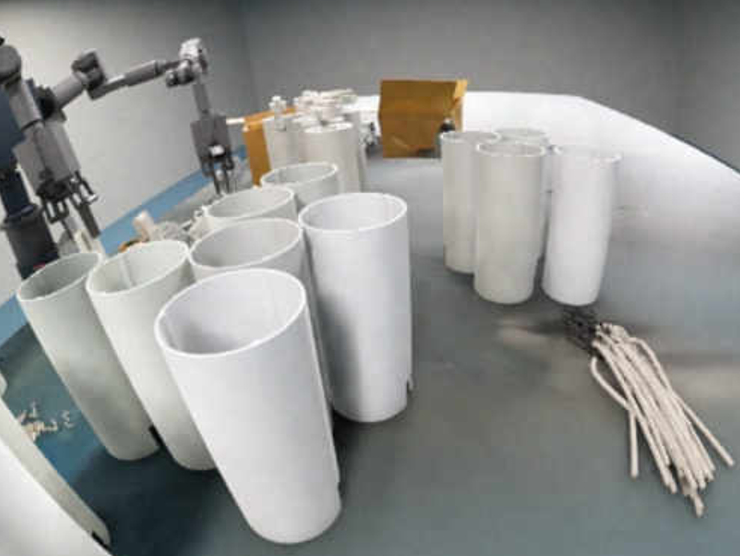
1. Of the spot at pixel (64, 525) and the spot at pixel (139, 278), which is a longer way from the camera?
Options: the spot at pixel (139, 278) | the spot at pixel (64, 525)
the spot at pixel (139, 278)
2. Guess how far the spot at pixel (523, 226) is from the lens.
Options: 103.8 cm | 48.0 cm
48.0 cm
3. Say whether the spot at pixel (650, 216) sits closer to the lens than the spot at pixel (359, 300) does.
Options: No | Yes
No
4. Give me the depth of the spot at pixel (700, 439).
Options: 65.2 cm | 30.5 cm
30.5 cm
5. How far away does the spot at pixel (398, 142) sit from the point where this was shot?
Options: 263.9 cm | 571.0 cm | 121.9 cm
121.9 cm
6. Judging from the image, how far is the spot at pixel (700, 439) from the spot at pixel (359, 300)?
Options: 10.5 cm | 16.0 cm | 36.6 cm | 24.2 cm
36.6 cm
